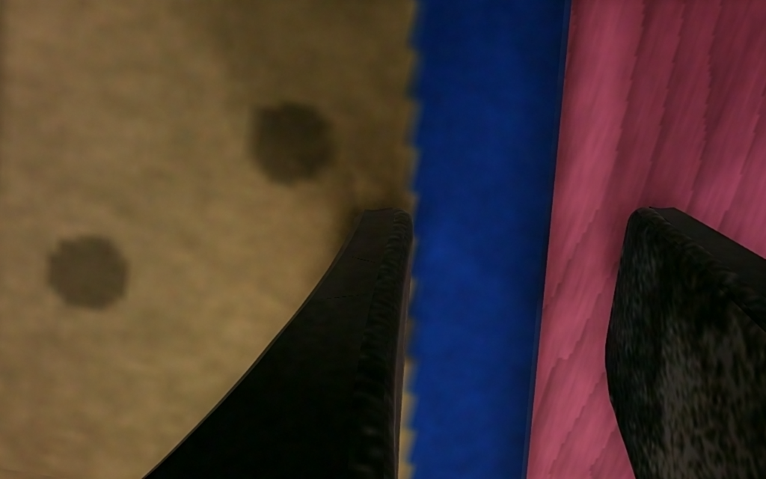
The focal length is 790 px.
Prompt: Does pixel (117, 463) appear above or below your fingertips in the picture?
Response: below

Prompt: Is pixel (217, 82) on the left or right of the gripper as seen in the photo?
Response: left

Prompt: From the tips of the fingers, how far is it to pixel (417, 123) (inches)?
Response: 0.7 in

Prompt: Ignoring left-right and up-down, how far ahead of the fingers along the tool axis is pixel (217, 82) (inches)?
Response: 0.2 in

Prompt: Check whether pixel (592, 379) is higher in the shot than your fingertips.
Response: no

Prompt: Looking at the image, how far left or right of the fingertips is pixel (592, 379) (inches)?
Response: right 0.5 in

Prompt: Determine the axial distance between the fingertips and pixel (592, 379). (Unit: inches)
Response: 0.2 in

